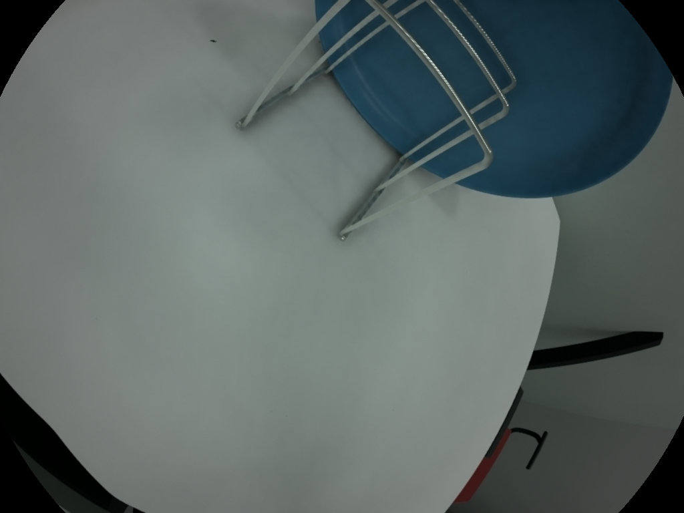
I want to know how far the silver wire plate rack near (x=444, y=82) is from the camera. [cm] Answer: Approximately 4.7 centimetres
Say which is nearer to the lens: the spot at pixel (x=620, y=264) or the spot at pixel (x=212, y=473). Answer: The spot at pixel (x=212, y=473)
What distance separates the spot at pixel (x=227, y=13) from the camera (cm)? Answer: Approximately 11.1 centimetres
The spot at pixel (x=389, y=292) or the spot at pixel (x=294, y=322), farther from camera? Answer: The spot at pixel (x=389, y=292)
